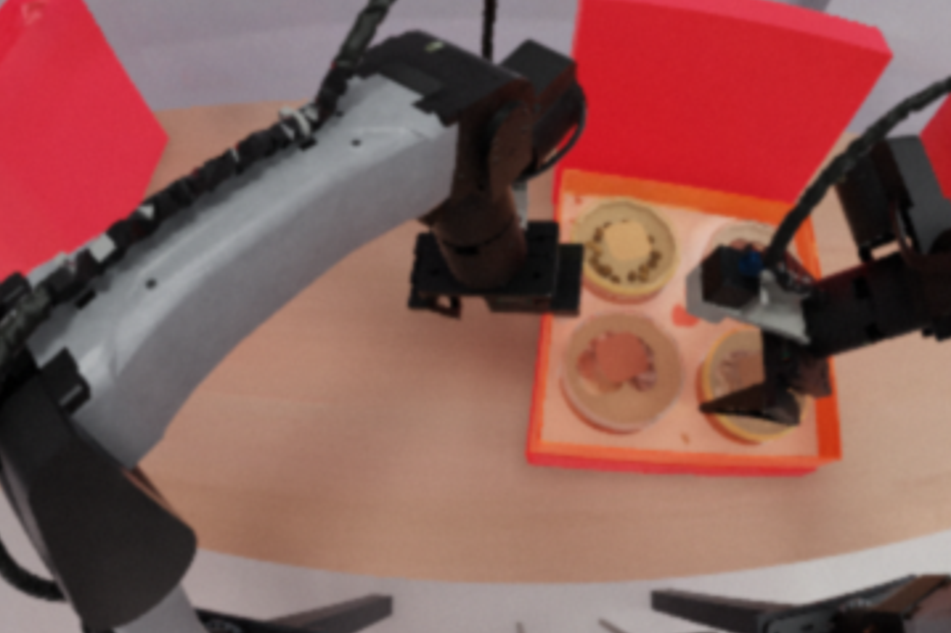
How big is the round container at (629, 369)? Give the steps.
Physical size ≈ 11.4 cm
Opposite edges: (559, 370), (686, 370)
Size in the image = 686 - 559 = 127 px
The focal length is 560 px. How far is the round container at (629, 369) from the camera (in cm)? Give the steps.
Depth = focal length * physical size / size in the image = 560 * 11.4 / 127 = 50.3 cm
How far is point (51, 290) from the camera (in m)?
0.114
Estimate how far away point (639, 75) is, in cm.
47.2
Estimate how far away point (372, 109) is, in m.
0.208
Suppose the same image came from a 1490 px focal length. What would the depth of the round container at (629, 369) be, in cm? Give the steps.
Depth = focal length * physical size / size in the image = 1490 * 11.4 / 127 = 133.7 cm
